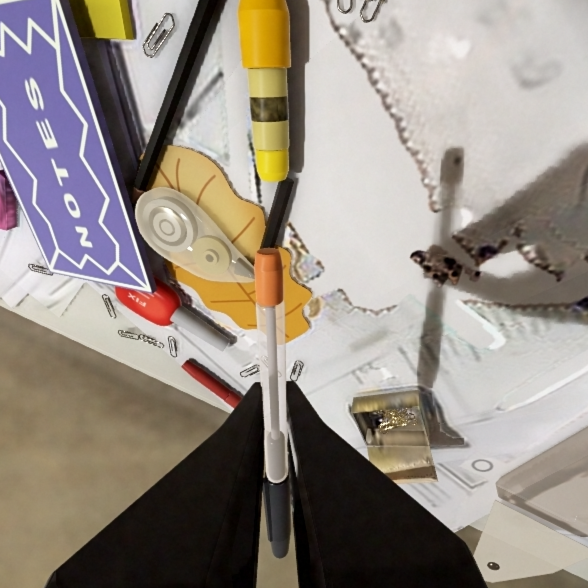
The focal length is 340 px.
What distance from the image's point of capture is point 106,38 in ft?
0.547

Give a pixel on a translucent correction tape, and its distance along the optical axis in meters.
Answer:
[169, 228], 0.202 meters

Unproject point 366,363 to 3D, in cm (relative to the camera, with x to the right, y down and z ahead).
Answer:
(5.0, 4.8, 23.4)

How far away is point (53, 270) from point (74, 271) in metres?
0.024

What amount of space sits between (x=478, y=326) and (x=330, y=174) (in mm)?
122

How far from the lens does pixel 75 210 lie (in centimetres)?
21.4

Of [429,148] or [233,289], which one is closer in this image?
[429,148]

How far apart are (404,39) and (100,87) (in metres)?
0.155

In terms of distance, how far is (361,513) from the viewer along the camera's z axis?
0.050 meters

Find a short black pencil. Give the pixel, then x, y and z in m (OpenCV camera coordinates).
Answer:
(277, 211), at (-0.009, -0.045, 0.183)

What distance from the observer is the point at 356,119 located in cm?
15.7

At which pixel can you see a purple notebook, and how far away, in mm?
[69, 145], 190 mm

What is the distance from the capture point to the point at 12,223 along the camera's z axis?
25.1 centimetres

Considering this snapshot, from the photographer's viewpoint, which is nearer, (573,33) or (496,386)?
(573,33)

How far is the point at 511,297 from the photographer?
0.595 feet

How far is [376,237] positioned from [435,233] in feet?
0.099

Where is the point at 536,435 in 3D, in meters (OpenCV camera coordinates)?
(0.164, 0.096, 0.227)

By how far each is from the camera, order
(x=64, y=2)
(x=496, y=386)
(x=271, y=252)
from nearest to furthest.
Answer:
(x=271, y=252) → (x=64, y=2) → (x=496, y=386)

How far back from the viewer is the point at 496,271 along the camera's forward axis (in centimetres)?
17.6

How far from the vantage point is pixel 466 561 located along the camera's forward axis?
0.041 meters

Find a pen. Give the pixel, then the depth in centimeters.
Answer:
(268, 331), 9.7 centimeters
